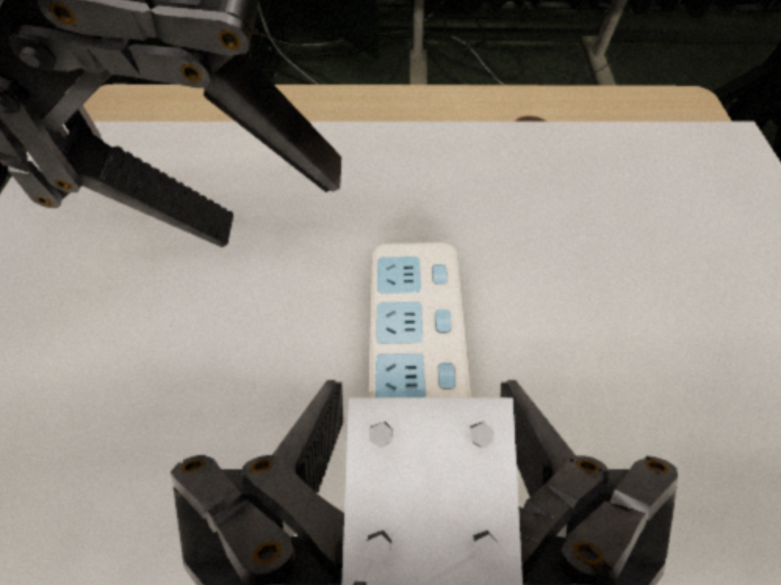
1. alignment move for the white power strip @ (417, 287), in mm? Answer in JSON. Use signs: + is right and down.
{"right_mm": -2, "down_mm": -32}
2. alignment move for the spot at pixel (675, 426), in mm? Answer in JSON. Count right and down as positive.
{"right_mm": 186, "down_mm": 64}
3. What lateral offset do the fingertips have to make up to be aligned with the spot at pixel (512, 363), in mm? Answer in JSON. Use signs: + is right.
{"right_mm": 73}
